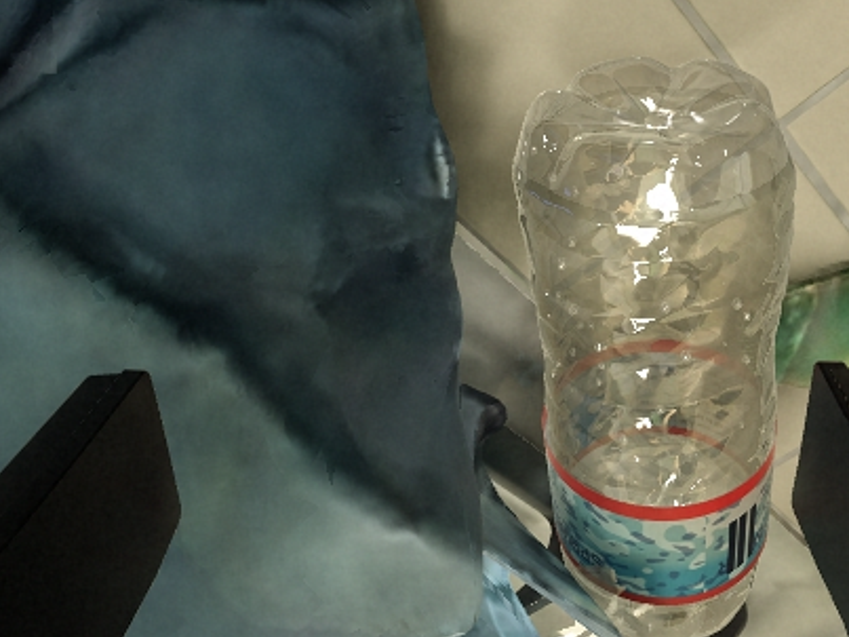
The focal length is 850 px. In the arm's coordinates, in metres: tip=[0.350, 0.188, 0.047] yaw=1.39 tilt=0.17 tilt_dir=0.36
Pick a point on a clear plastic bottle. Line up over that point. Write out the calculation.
Clear plastic bottle: pixel (668, 309)
Where the gripper would land: (461, 56)
Error right in the picture ≈ 0.038 m
Error up in the picture ≈ -0.031 m
Picture right, in the arm's axes = (cos(yaw), sin(yaw)) = (cos(1.39), sin(1.39)) = (0.180, 0.984)
Picture up, in the arm's axes = (-sin(yaw), cos(yaw)) = (-0.984, 0.180)
Move = error right × picture right + error up × picture up = 0.038 × (0.180, 0.984) + (-0.031) × (-0.984, 0.180) = (0.037, 0.032) m
Target = tip + move = (0.350, 0.188) + (0.037, 0.032) = (0.387, 0.220) m
Length of the move = √(0.037² + 0.032²) = 0.049 m
Lined up to begin with (within 0.02 m)? 0.049 ≥ 0.02, so no
